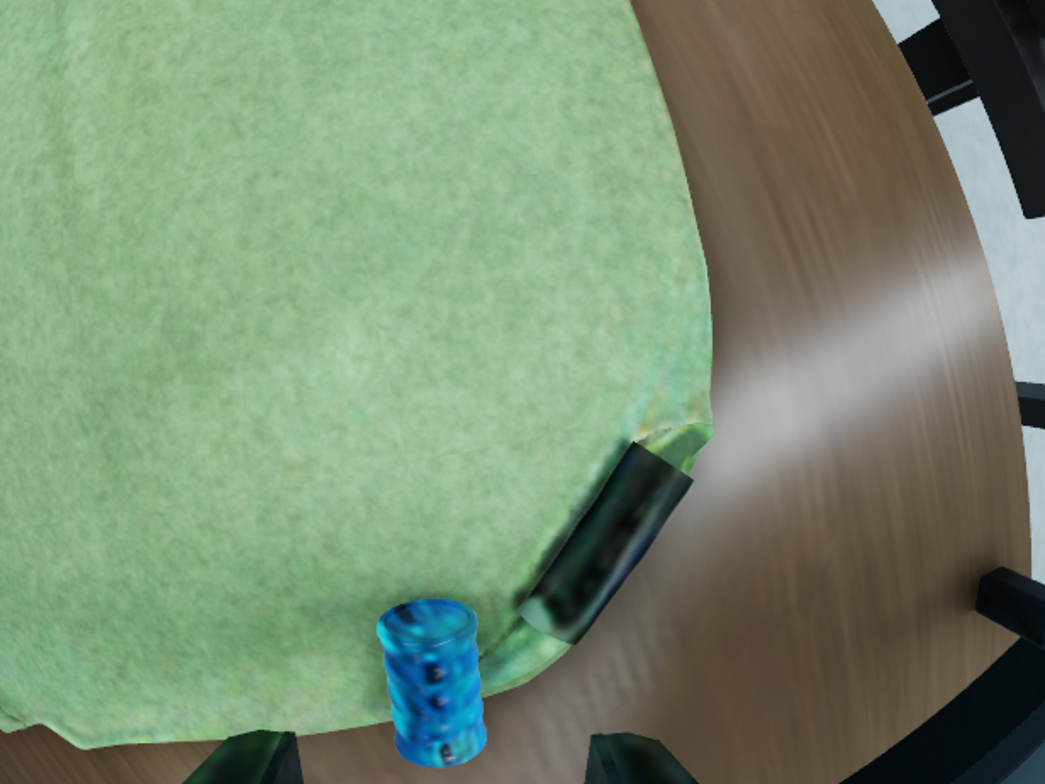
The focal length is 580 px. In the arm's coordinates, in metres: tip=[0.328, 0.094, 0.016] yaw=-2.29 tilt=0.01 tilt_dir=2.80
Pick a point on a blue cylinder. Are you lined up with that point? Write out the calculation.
Blue cylinder: pixel (426, 700)
Going straight down, the gripper lands at: (444, 698)
Offset right in the image: about -0.004 m
Offset up in the image: about 0.000 m
Image right, in the arm's axes = (cos(yaw), sin(yaw)) = (cos(-2.29), sin(-2.29)) = (-0.659, -0.752)
Image up, in the arm's axes = (-sin(yaw), cos(yaw)) = (0.752, -0.659)
Move = offset right * image right + offset up * image up = -0.004 * (-0.659, -0.752) + 0.000 * (0.752, -0.659) = (0.003, 0.003) m
New position = tip + move = (0.328, 0.094) + (0.003, 0.003) = (0.331, 0.097) m
Length of the move = sqrt(0.003^2 + 0.003^2) = 0.004 m
Lined up (within 0.02 m)? 0.004 < 0.02, so yes
